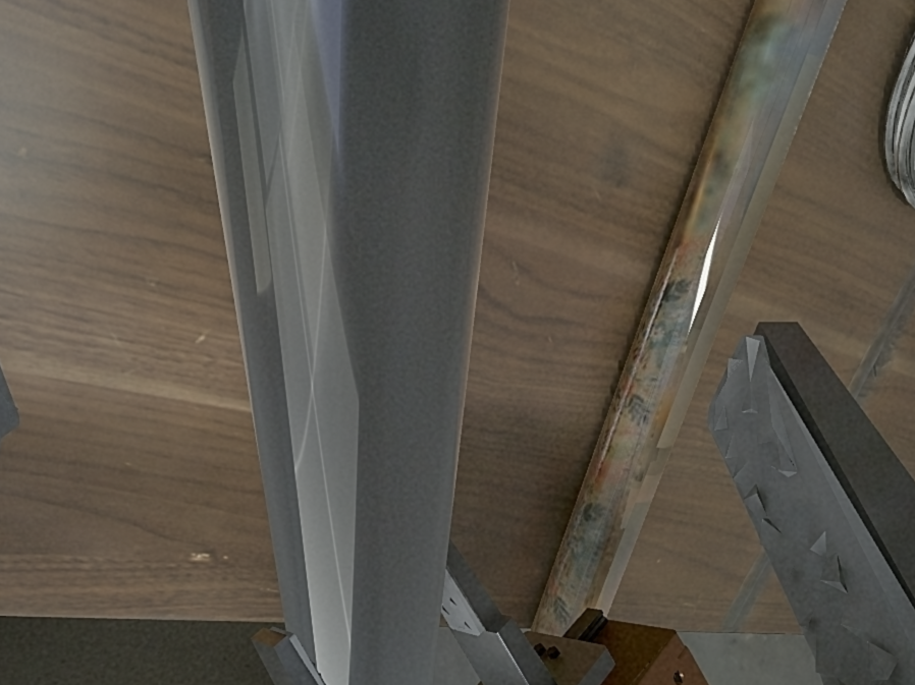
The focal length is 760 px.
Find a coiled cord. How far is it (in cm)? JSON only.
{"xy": [907, 145], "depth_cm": 40.6}
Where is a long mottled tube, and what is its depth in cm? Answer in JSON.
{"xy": [740, 155], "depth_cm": 34.3}
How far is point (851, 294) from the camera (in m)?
0.46
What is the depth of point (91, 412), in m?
0.30
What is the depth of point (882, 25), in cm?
39.0
